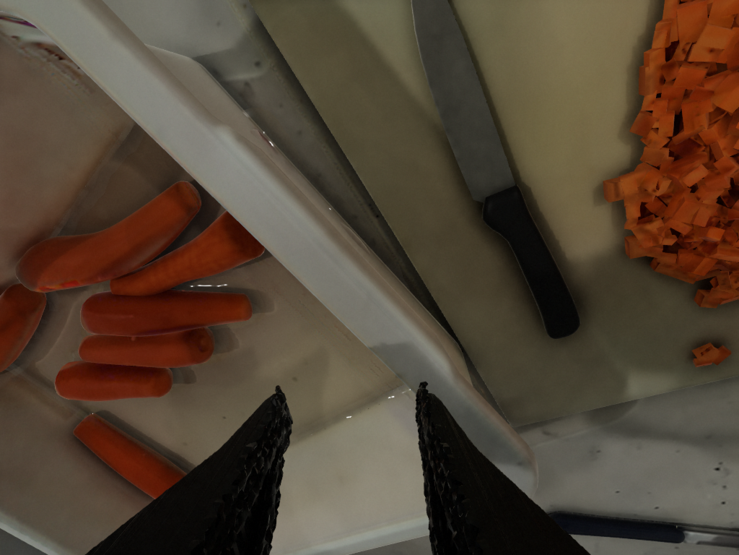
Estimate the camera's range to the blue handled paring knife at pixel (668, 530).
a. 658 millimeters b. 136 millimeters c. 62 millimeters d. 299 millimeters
d
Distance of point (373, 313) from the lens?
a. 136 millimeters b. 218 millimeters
a
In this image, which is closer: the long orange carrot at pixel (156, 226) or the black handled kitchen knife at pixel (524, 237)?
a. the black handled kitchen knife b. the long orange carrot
a
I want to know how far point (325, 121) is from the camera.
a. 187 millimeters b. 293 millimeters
a
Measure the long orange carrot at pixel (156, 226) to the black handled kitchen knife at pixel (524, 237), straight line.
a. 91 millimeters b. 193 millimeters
b
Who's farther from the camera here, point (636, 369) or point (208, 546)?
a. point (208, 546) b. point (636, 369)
b
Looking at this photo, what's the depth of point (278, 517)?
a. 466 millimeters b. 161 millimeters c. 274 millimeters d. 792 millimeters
c
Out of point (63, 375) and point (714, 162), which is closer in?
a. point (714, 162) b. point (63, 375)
a
